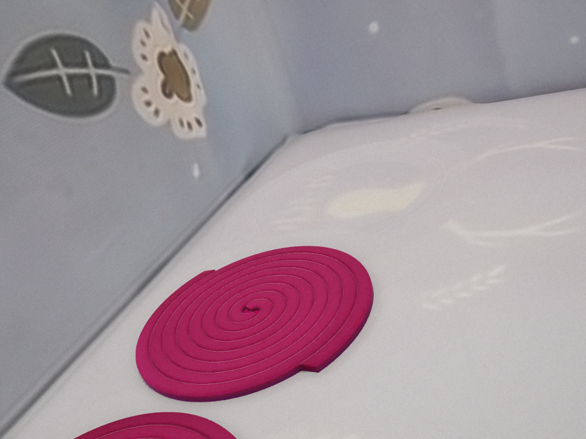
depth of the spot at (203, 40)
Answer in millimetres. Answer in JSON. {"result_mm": 472}
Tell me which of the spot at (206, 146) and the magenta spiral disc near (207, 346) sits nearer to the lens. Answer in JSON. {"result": "magenta spiral disc near (207, 346)"}
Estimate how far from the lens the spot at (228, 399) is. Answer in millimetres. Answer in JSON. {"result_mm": 281}
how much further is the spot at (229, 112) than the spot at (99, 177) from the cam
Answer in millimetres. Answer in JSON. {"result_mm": 123}
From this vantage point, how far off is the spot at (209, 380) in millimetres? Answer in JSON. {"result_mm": 290}
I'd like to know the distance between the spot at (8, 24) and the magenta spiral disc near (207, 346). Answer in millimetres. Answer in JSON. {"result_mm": 188}
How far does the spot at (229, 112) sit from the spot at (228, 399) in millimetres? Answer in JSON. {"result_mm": 266}
